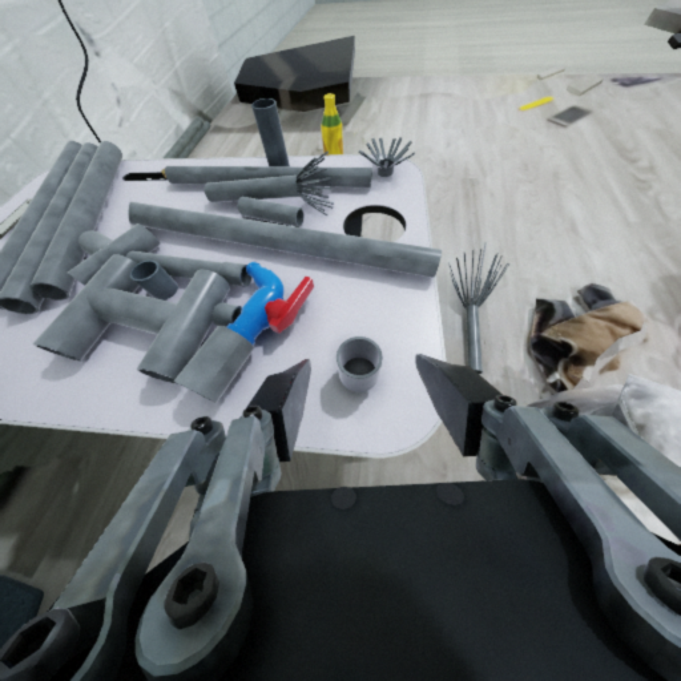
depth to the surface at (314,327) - 22.9cm
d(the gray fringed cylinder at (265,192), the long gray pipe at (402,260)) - 19.1cm
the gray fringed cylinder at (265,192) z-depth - 29.7cm
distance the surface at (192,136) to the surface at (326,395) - 115.1cm
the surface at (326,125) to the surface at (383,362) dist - 76.4cm
